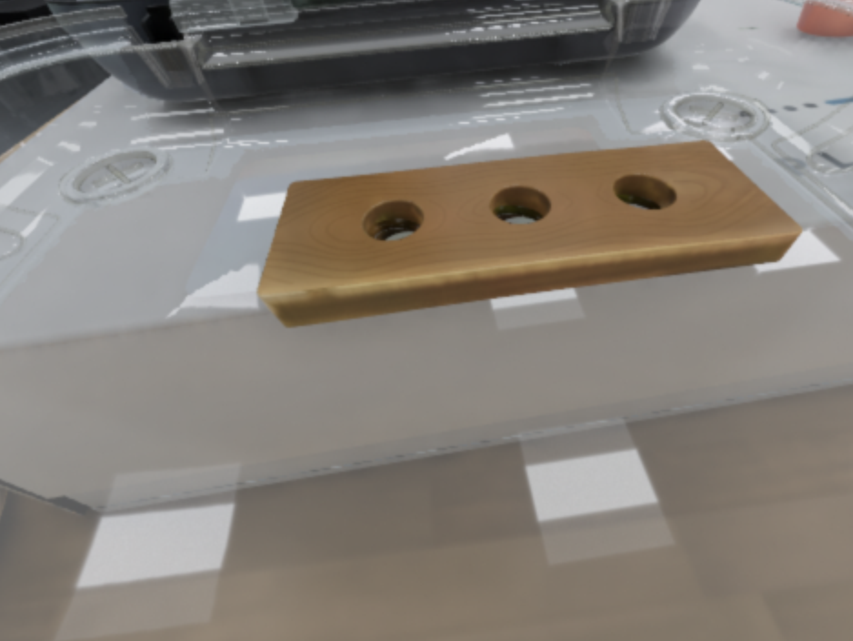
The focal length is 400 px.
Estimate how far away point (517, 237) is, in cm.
8.7
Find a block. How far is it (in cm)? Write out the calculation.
Position in the image: (592, 230)
Edge pixels: (267, 257), (761, 191)
Apparent size = sqrt((761 - 267)**2 + (257 - 191)**2) = 498 px
Real size ~ 11.4 cm
Depth = focal length * real size / apparent size = 400 * 11.4 / 498 = 9.2 cm
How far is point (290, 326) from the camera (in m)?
0.09
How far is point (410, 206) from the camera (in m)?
0.10
